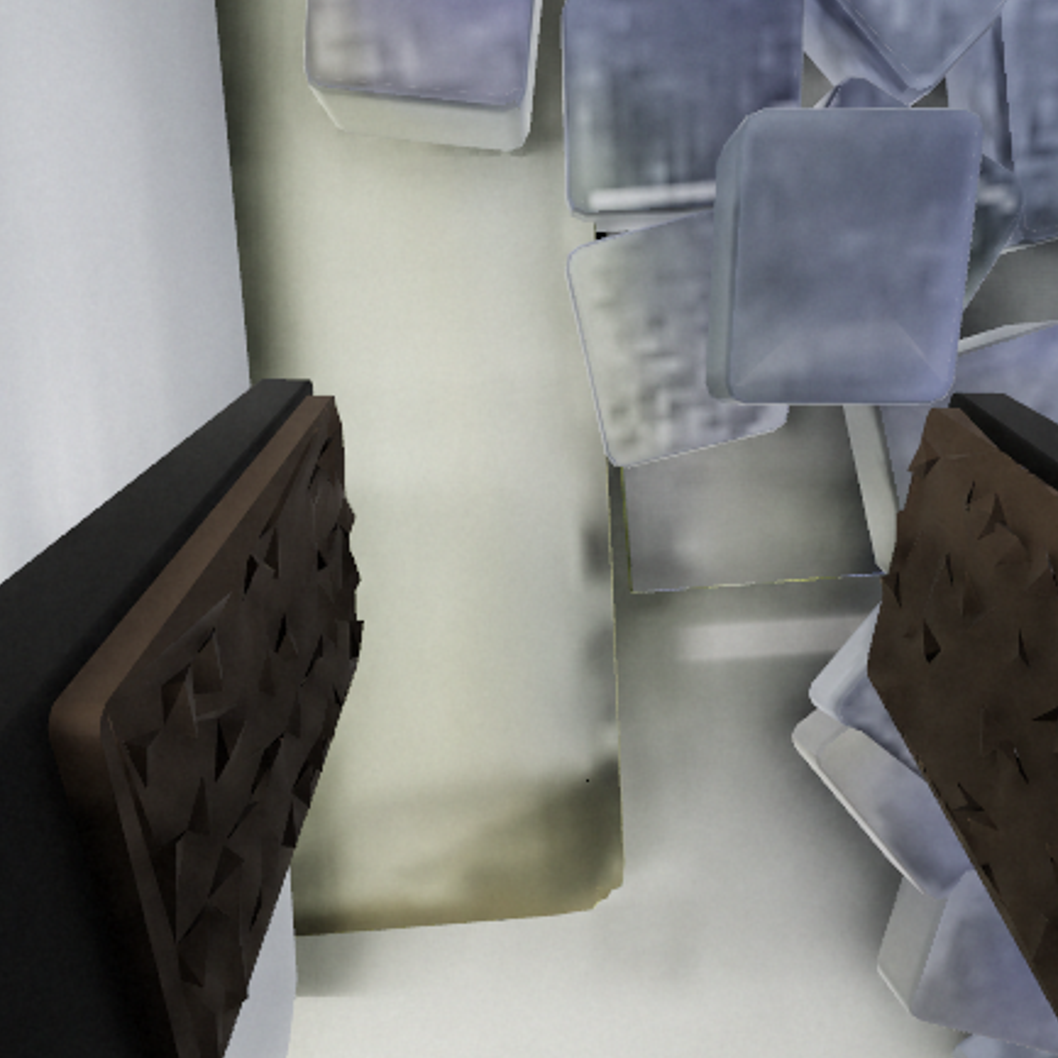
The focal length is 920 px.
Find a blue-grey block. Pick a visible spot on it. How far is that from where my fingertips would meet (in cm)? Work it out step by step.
Where the fingertips would meet: pixel (621, 541), depth ≈ 7.9 cm
Blue-grey block: pixel (827, 208), depth ≈ 10.4 cm
Ahead = object depth - fingertip depth = 10.4 - 7.9 = 2.5 cm
Right of the fingertips ≈ 2.6 cm
Down from the fingertips ≈ -4.1 cm
Straight-line distance = √(ahead² + right² + down²) = √(2.5² + 2.6² + (-4.1)²) = 5.5 cm
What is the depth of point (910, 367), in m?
0.11
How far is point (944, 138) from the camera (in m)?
0.10
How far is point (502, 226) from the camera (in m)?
0.12
